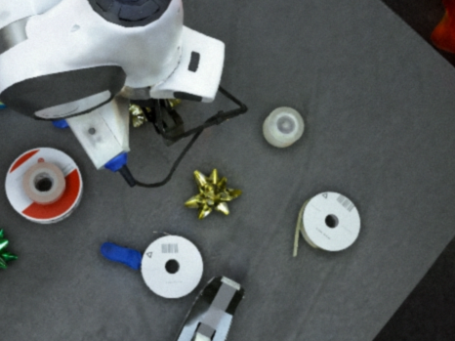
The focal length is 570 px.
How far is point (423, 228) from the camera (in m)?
0.831
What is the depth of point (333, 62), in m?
0.868
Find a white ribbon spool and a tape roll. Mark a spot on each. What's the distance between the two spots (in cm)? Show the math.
White ribbon spool: pixel (156, 278), depth ≈ 75.2 cm
Tape roll: pixel (59, 175), depth ≈ 74.0 cm
Offset across the image ≈ 18.5 cm
Depth offset = 75.2 - 74.0 = 1.2 cm
Total distance = √(offset across the image² + depth offset²) = √(18.5² + 1.2²) = 18.5 cm
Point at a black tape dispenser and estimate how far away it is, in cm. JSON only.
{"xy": [206, 313], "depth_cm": 71.5}
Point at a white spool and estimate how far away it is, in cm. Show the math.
Pixel: (342, 221)
Edge pixels: (296, 226), (359, 218)
Size in the image = √((359 - 296)² + (226 - 218)²) = 64 px
Actual size ≈ 8.9 cm
Depth = focal length · actual size / size in the image = 570 · 8.9 / 64 = 79.3 cm
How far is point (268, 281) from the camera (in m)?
0.789
